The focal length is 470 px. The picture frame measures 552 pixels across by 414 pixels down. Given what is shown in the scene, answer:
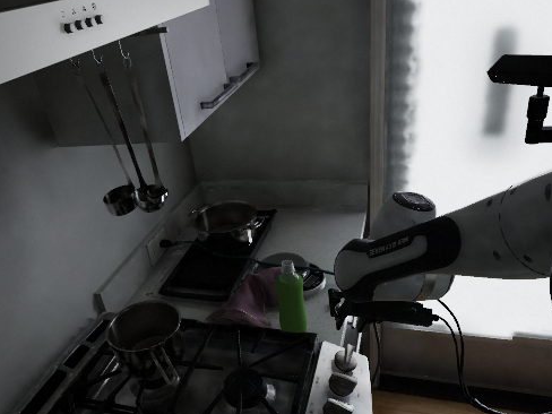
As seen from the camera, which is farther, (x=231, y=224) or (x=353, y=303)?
(x=231, y=224)

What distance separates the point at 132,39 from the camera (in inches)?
36.43

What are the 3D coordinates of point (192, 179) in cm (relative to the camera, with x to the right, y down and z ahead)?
(-32.5, -10.6, 182.7)

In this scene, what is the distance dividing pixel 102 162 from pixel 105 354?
0.512m

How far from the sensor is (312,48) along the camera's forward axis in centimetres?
153.5

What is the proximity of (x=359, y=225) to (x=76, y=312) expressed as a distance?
36.56 inches

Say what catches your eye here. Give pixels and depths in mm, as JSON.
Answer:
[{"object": "cabinet door", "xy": [231, 3], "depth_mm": 1304}, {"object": "black griddle", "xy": [226, 279], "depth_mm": 1372}, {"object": "green bottle", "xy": [287, 292], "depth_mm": 1089}, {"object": "steel saucepan", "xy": [139, 341], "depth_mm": 1115}, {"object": "pink cloth", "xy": [255, 285], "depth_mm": 1245}]

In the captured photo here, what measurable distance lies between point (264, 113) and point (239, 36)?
34.5 cm

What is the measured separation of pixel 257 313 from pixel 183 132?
50.2cm

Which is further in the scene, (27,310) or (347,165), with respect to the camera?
(347,165)

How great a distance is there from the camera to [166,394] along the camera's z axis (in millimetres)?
1064

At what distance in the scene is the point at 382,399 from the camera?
205.0 cm

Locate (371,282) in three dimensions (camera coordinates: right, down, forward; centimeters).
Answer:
(13.5, 10.9, 68.8)

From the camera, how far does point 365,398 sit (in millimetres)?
988

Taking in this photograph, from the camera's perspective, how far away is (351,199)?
5.659ft

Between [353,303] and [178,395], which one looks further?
[178,395]

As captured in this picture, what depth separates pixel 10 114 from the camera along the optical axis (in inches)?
37.73

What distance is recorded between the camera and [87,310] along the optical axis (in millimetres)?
1204
